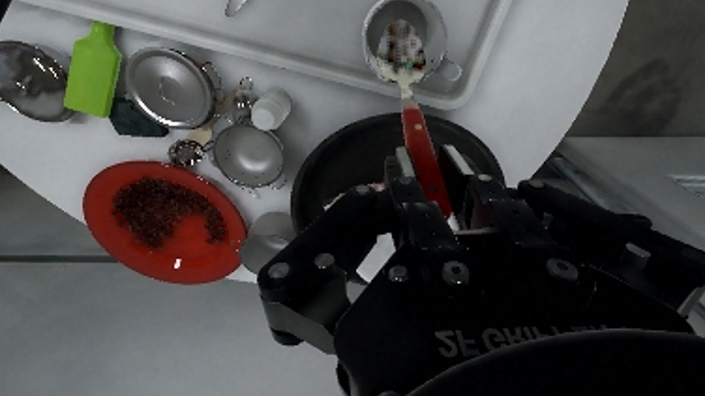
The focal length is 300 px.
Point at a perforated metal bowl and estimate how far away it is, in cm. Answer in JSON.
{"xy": [261, 149], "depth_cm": 44.6}
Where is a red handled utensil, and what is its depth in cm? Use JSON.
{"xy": [407, 70], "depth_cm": 25.1}
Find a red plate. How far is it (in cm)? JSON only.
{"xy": [190, 244], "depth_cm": 54.5}
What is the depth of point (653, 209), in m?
0.820
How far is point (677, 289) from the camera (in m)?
0.083
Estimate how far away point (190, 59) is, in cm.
35.6
